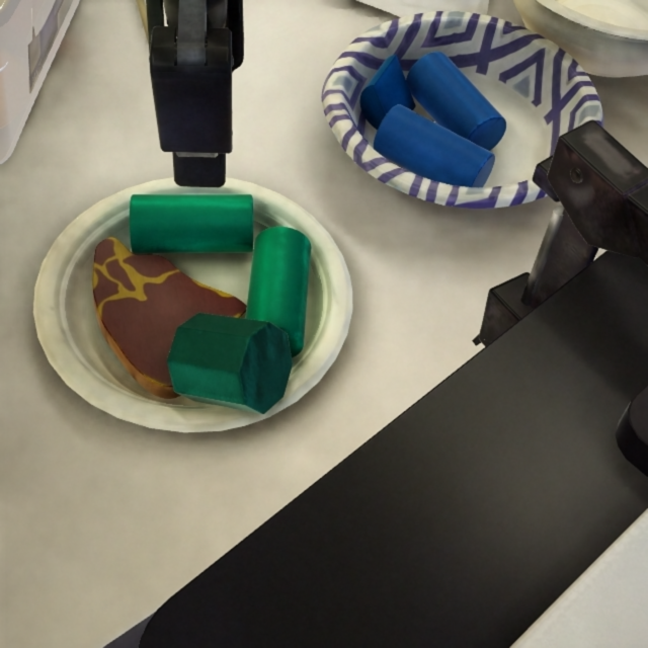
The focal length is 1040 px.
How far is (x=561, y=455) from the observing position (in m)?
0.310

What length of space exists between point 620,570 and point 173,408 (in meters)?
0.233

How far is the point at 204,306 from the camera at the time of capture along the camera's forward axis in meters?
0.496

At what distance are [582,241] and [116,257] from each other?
9.64 inches

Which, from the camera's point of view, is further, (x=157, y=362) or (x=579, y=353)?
(x=157, y=362)

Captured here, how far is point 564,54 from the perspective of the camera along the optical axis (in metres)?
0.581

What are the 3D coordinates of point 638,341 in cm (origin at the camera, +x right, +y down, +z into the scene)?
(10.2, 0.6, 33.6)

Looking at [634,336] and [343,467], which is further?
[634,336]

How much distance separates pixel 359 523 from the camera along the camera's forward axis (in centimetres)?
29.2

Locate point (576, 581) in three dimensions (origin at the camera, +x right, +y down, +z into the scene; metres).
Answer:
(0.068, 0.069, 0.278)

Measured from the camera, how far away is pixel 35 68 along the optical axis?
0.562 meters

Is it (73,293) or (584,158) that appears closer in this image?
(584,158)

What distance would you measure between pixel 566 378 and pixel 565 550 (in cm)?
5.8

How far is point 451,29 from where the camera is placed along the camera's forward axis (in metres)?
0.598

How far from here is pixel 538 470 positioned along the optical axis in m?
0.306

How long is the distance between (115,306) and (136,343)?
0.94 inches

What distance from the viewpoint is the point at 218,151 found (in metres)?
0.390
